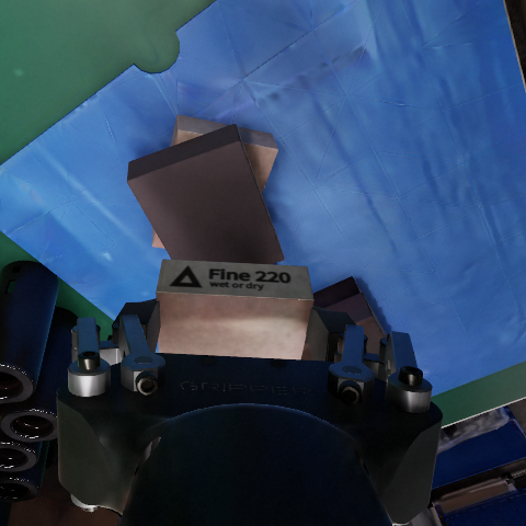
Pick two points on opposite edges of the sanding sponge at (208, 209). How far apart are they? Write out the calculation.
Real size ≈ 7.3 cm
Edge pixels: (154, 229), (260, 191)
Size in pixels = √((260 − 154)² + (229 − 191)²) = 113 px
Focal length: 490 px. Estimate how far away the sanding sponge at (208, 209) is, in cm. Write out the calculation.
Depth = focal length × real size / size in pixels = 490 × 7.3 / 113 = 31.7 cm
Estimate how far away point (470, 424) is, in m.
1.786
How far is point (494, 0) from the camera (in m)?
0.289
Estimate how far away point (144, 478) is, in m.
0.084
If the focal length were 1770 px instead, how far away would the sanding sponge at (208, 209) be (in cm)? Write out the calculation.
Depth = focal length × real size / size in pixels = 1770 × 7.3 / 113 = 114.3 cm
